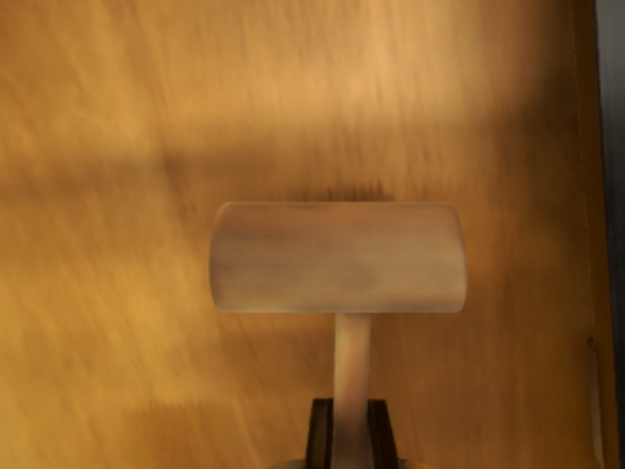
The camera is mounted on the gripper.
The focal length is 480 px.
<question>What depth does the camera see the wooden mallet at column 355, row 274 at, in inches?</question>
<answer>Around 4.5 inches.</answer>
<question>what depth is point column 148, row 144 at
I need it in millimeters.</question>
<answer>Somewhere near 181 millimeters.</answer>
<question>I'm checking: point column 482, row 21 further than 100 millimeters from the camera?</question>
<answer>Yes</answer>
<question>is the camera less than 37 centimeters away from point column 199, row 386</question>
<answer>Yes</answer>
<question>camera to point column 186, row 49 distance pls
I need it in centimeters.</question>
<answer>About 17.1 centimeters.</answer>
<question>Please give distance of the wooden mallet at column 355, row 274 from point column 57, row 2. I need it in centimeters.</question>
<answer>14.4 centimeters</answer>
